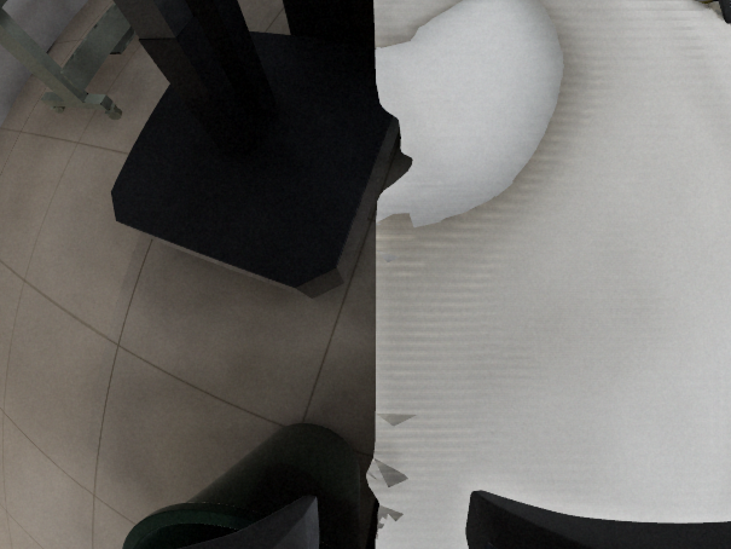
<question>What's the range from the camera to the point at [442, 218]?</question>
<answer>103 millimeters</answer>
<question>checking depth order, the point at [179, 5] or the point at [532, 362] nearer the camera?</question>
<answer>the point at [532, 362]</answer>
<question>In this picture, how far from the camera is the point at [553, 486]?</question>
<answer>87 millimeters</answer>
<question>What's the depth of the point at [721, 243] in this frame?</question>
<answer>99 millimeters</answer>
<question>Depth estimate for the point at [407, 127], please.</question>
<answer>111 millimeters</answer>
<question>Depth of the point at [689, 267] from the viewer?</question>
<answer>97 millimeters</answer>
